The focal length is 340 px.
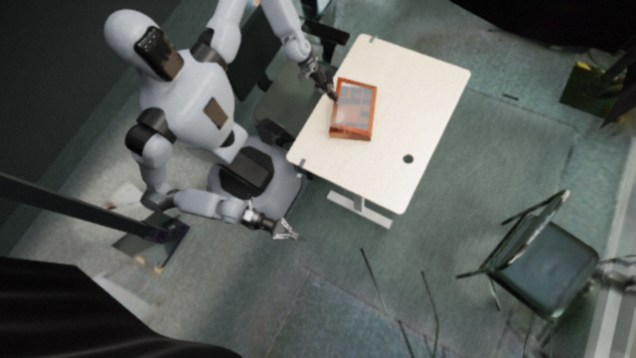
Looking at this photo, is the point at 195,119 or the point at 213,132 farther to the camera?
the point at 213,132

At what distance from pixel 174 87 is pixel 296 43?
48.6cm

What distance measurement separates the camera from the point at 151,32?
88.9cm

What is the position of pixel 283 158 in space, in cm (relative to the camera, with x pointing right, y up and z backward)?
(-20.6, 12.3, -206.3)

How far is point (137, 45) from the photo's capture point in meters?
0.880

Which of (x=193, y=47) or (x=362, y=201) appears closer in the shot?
(x=193, y=47)

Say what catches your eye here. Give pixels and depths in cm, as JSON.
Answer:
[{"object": "brown wooden compartment box", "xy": [356, 126], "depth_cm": 154.5}]

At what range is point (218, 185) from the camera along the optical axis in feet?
6.685

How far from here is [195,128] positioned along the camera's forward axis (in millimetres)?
1154

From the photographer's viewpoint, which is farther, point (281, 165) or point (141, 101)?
point (281, 165)

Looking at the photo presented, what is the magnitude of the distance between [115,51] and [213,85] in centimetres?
30.5

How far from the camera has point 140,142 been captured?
1085 millimetres

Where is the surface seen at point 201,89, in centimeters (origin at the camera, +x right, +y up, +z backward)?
(-38.4, 29.2, -112.7)

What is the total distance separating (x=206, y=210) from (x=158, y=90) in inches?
17.87

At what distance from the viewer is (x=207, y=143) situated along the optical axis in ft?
4.187

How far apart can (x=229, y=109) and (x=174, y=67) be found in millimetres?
304

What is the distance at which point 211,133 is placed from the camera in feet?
4.064

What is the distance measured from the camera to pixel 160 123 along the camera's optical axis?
42.88 inches
